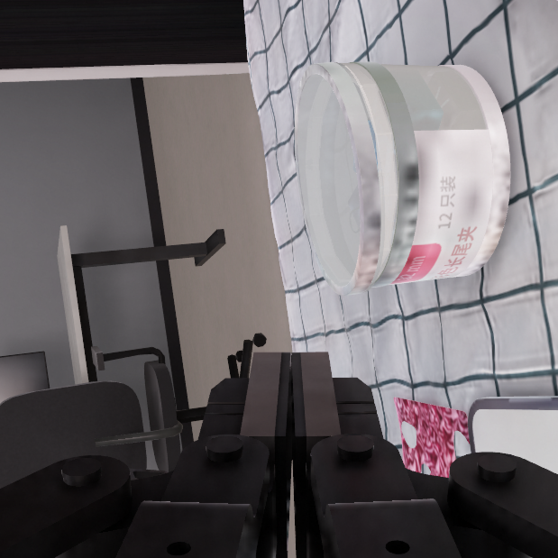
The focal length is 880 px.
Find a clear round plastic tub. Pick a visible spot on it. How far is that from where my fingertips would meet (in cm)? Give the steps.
Where the fingertips would meet: at (291, 416), depth ≈ 15.7 cm
Clear round plastic tub: at (455, 221), depth ≈ 36.6 cm
Forward = object depth - fingertip depth = 36.6 - 15.7 = 20.9 cm
Right of the fingertips ≈ 6.6 cm
Down from the fingertips ≈ -7.3 cm
Total distance = √(forward² + right² + down²) = √(20.9² + 6.6² + (-7.3)²) = 23.1 cm
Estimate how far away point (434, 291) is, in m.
0.45
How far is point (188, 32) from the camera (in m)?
1.22
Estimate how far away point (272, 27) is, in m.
0.64
